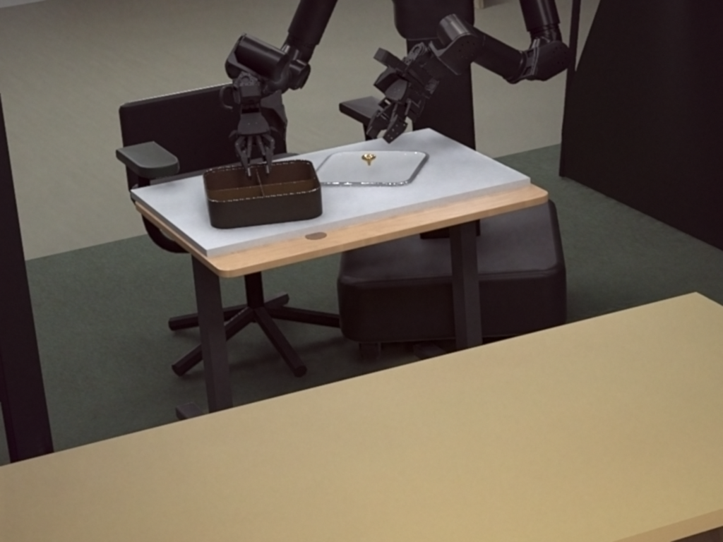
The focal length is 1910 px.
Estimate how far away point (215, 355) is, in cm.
436.7
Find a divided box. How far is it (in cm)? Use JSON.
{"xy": [225, 191], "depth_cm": 429.1}
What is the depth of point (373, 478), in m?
2.636
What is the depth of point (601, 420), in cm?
275.2
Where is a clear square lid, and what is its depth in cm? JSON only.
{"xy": [362, 170], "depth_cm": 448.8}
